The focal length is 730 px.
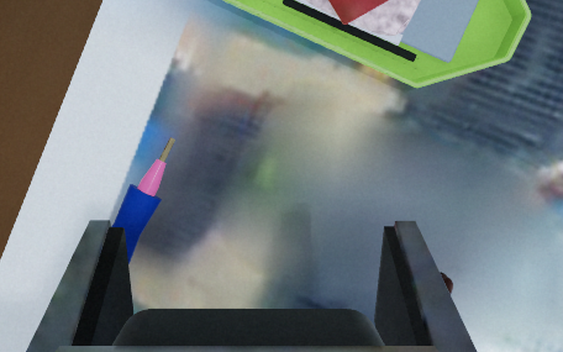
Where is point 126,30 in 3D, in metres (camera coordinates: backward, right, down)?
(-0.237, -0.051, -0.048)

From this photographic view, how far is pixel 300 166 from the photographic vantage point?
0.740ft

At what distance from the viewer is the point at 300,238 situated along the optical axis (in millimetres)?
224

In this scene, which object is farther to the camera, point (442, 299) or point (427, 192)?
point (427, 192)

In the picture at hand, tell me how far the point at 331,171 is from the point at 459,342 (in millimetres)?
114

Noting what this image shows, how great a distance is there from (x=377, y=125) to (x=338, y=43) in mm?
28

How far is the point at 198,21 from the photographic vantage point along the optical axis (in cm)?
23.4

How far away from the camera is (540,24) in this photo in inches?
8.58

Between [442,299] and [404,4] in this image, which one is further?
[404,4]

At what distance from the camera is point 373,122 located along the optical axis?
22.3 cm

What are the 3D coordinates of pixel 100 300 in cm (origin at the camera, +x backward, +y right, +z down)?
(-12.3, -3.1, 2.1)

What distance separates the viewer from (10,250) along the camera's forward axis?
23.8cm

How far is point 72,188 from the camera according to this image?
236 mm

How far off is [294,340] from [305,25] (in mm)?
178

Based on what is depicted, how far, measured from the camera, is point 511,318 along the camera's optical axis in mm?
213

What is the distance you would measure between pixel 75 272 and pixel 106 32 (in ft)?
0.424

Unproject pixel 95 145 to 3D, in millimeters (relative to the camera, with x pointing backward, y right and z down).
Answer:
(-236, -61, -10)

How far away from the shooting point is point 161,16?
0.236 metres

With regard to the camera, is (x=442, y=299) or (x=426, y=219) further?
(x=426, y=219)

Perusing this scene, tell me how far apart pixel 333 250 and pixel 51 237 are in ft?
0.305
